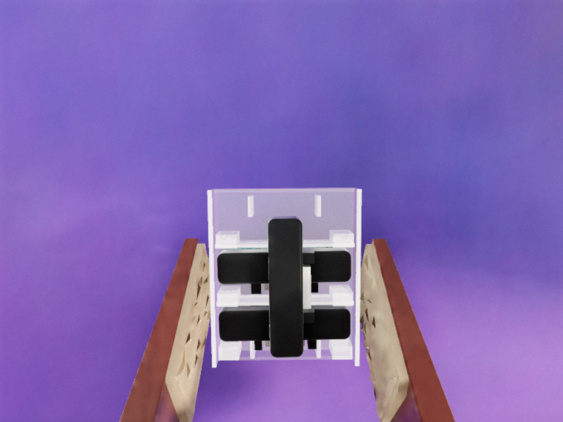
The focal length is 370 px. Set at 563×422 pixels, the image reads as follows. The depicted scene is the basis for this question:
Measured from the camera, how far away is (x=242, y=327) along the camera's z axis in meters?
0.111

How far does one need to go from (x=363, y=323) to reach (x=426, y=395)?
3.5 centimetres

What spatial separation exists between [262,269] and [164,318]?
0.033 meters

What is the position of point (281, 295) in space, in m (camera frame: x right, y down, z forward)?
(0.000, 0.023, 0.103)

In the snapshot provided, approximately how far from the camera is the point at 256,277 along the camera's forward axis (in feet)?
0.359

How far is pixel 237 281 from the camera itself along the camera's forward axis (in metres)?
0.110

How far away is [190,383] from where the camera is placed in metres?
0.087

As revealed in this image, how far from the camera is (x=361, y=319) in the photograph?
107mm

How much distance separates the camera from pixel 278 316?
10.3cm

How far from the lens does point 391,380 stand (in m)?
0.078

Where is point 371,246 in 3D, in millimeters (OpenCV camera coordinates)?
(25, 10, 103)

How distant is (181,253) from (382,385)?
0.195 ft

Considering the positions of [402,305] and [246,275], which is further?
[246,275]

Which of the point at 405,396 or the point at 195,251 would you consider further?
the point at 195,251

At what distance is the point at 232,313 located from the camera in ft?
0.363

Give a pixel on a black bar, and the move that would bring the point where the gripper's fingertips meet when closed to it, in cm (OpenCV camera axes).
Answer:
(282, 278), offset (-0.1, 0.1, -0.9)
